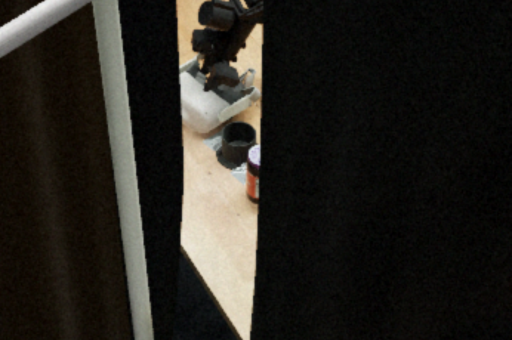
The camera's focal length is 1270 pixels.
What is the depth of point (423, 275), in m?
2.337
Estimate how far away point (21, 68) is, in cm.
150.7
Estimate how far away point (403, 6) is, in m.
1.756
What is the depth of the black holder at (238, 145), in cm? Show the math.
True size: about 11.0 cm
Edge pixels: (221, 164), (248, 124)
Size in the image = sqrt((248 - 221)^2 + (164 - 124)^2) = 48 px
Depth = focal length * true size / size in the image = 1270 * 11.0 / 48 = 291.0 cm
